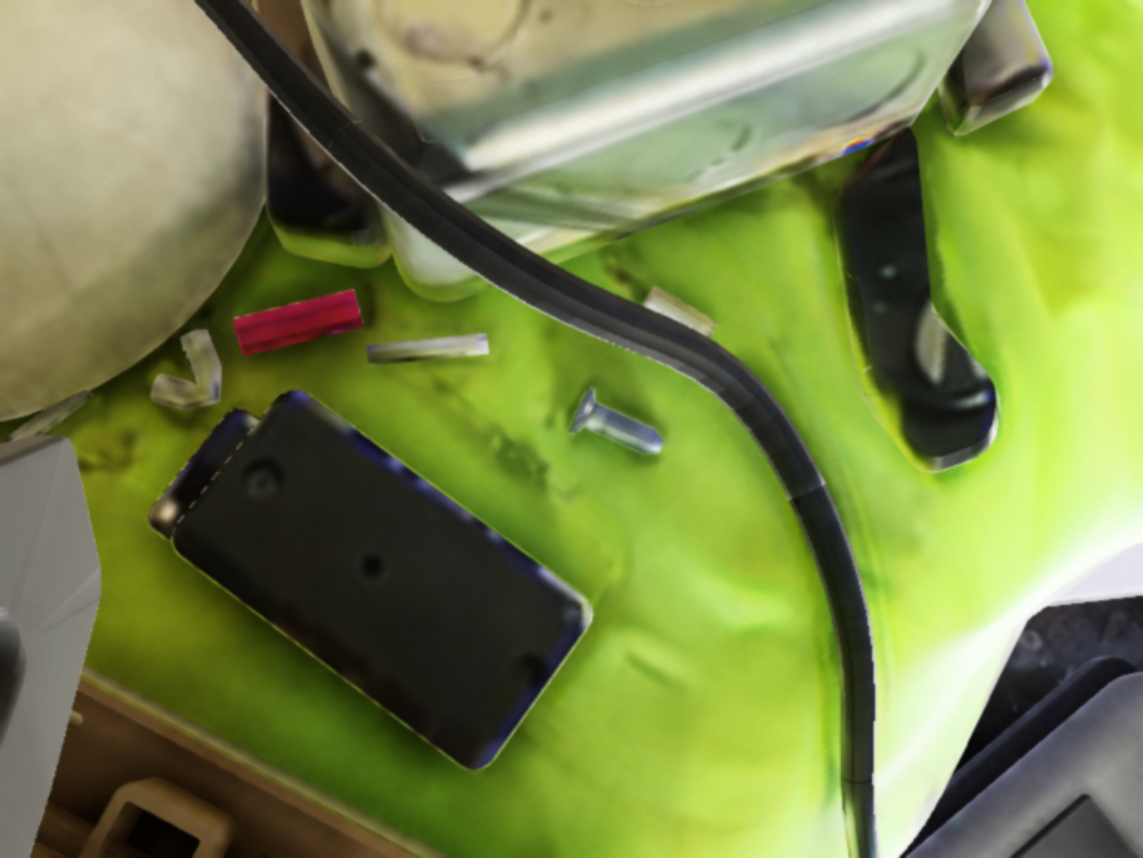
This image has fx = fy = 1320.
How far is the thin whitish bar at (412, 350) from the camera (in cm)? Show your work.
True size ≈ 2.0 cm
Opposite edges: (367, 355), (488, 343)
Size in the image = √((488 - 367)² + (355 - 343)²) = 122 px
Depth = focal length × true size / size in the image = 1320 × 2.0 / 122 = 21.6 cm
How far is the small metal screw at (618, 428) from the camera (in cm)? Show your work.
True size ≈ 1.6 cm
Opposite edges: (576, 408), (659, 449)
Size in the image = √((659 - 576)² + (449 - 408)²) = 93 px
Depth = focal length × true size / size in the image = 1320 × 1.6 / 93 = 22.7 cm
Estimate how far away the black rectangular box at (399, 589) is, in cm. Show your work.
True size ≈ 6.3 cm
Opposite edges: (203, 442), (539, 694)
Size in the image = √((539 - 203)² + (694 - 442)²) = 420 px
Depth = focal length × true size / size in the image = 1320 × 6.3 / 420 = 19.8 cm
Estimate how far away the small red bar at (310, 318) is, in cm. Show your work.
True size ≈ 2.0 cm
Opposite edges: (236, 337), (358, 307)
Size in the image = √((358 - 236)² + (337 - 307)²) = 126 px
Depth = focal length × true size / size in the image = 1320 × 2.0 / 126 = 21.0 cm
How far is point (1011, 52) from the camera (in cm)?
23.0
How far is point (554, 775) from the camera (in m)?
0.209
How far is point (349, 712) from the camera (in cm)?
21.5
